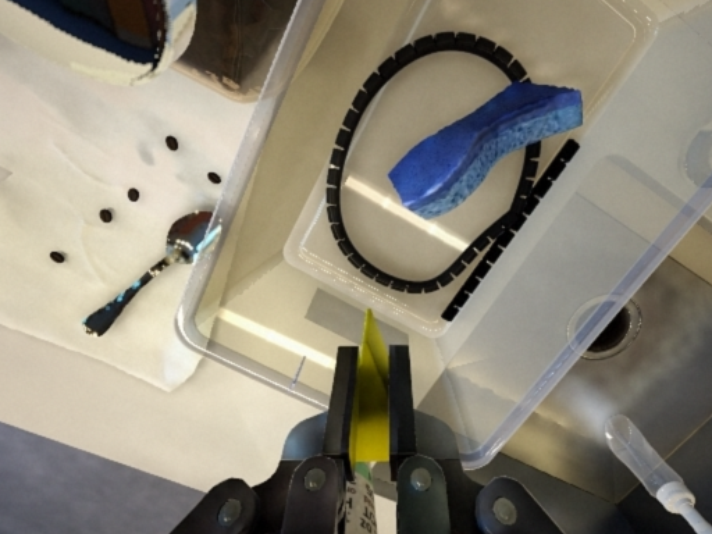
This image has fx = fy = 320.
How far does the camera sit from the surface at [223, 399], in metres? 0.328 m, roughly.
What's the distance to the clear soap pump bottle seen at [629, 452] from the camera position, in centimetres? It's about 45.8 cm away.
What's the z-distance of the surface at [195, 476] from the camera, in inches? About 14.2 in.
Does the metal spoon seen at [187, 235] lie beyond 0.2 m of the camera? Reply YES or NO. YES.
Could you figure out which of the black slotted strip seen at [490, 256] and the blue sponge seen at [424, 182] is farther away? I think the black slotted strip.
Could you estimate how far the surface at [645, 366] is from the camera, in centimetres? Approximately 47.3 cm.
